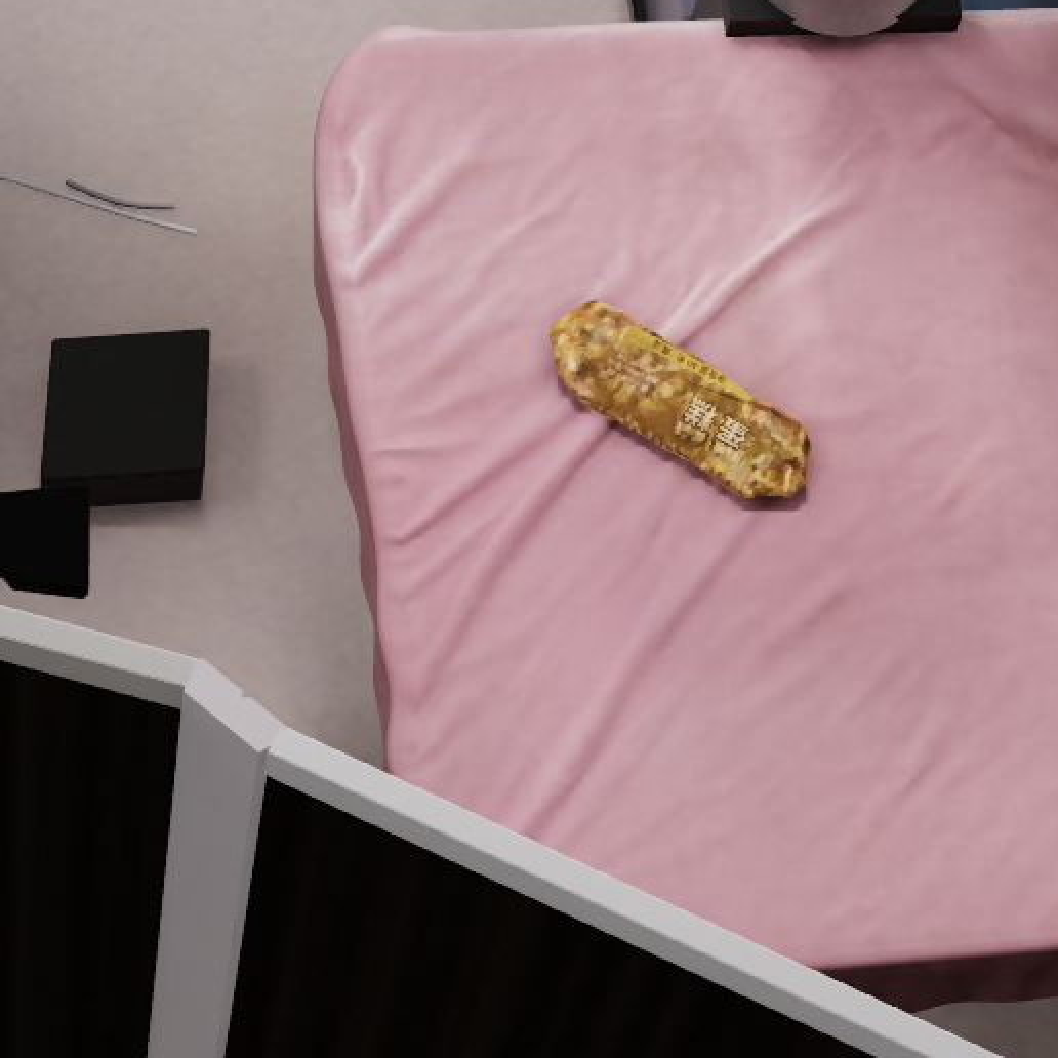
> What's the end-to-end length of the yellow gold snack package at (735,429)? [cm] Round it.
Approx. 21 centimeters.
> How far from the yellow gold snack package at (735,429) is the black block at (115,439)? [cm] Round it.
Approx. 85 centimeters.
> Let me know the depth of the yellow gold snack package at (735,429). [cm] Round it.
Approx. 353 centimeters.
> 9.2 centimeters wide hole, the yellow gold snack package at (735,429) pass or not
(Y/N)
Y.
